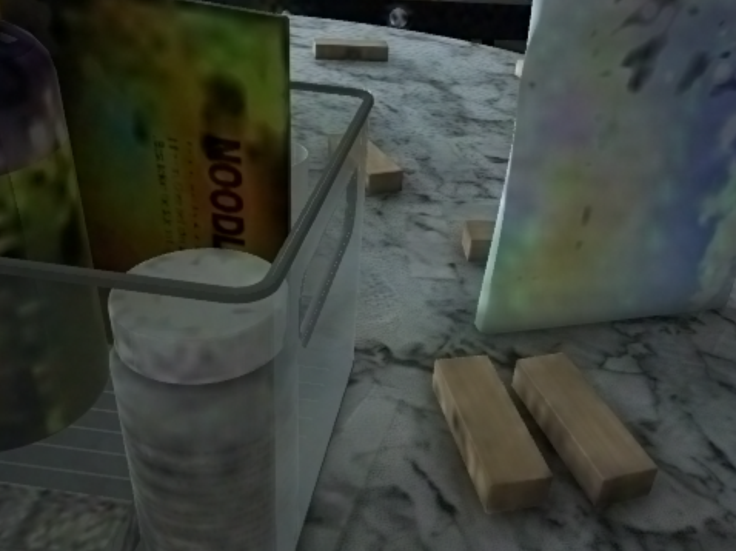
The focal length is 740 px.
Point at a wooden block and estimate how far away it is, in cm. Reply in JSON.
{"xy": [625, 467], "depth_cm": 27.9}
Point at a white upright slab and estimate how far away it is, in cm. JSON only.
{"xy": [635, 150], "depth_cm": 33.4}
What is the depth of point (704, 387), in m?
0.351
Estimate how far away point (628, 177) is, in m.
0.342
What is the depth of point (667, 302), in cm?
39.6
